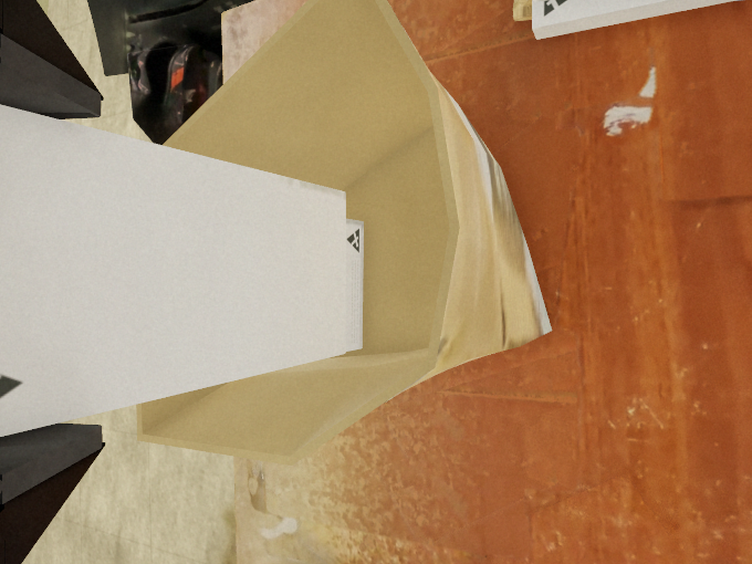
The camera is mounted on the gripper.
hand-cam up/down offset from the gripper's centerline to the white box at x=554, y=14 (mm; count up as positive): +133
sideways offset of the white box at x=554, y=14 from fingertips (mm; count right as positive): +171
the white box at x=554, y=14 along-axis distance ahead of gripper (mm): 141
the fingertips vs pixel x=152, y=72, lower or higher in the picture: lower
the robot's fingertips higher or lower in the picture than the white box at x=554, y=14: lower
